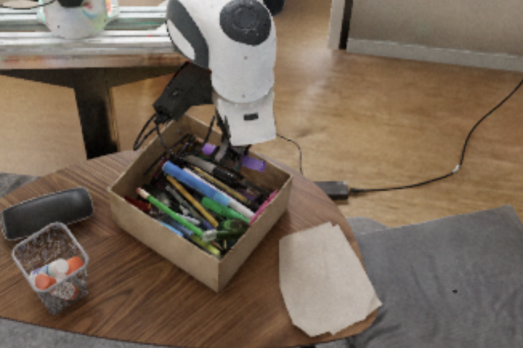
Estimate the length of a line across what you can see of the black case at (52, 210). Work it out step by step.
Real size ≈ 15.8 cm
Edge pixels: (1, 226), (91, 198)
Size in pixels = √((91 - 1)² + (226 - 198)²) = 94 px
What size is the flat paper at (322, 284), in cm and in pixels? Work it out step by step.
Real size ≈ 18.3 cm
Edge pixels: (296, 232), (344, 328)
Size in pixels = √((344 - 296)² + (328 - 232)²) = 107 px
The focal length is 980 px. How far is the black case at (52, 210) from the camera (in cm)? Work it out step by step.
Depth = focal length · real size / size in pixels = 980 · 15.8 / 94 = 164.7 cm
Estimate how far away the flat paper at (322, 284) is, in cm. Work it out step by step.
Depth = focal length · real size / size in pixels = 980 · 18.3 / 107 = 167.6 cm
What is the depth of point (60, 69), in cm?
222.8
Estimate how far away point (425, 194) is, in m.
2.78
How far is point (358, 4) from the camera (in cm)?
298.8
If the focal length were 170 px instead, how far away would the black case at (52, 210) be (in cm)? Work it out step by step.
Depth = focal length · real size / size in pixels = 170 · 15.8 / 94 = 28.6 cm
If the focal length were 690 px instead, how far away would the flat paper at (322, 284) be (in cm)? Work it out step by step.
Depth = focal length · real size / size in pixels = 690 · 18.3 / 107 = 118.0 cm
